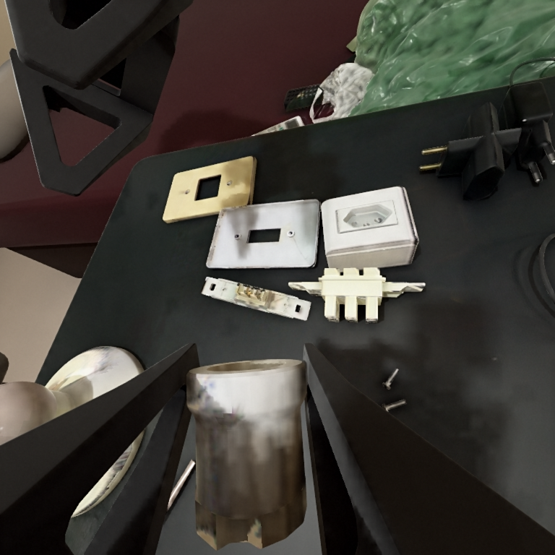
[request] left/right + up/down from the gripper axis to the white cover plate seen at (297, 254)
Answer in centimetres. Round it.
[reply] In the gripper's own frame, pointing the fingers straight at the white cover plate seen at (297, 254) calls for a shift of 3 centimetres to the right and 2 centimetres down.
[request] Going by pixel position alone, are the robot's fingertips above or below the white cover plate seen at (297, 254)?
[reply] In the frame, the robot's fingertips are below the white cover plate seen at (297, 254).
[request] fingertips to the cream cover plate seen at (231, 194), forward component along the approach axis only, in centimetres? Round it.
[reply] 25 centimetres from the fingertips.
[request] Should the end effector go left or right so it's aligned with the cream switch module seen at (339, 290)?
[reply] That's right.
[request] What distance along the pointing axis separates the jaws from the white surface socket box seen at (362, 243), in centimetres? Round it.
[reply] 11 centimetres or so.
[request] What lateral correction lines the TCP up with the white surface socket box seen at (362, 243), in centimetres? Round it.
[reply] 8 centimetres to the right to line up with the white surface socket box seen at (362, 243).
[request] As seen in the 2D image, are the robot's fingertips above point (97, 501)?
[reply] Yes.
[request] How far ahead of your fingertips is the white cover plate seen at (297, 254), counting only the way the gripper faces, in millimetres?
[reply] 167 millimetres along the approach axis.
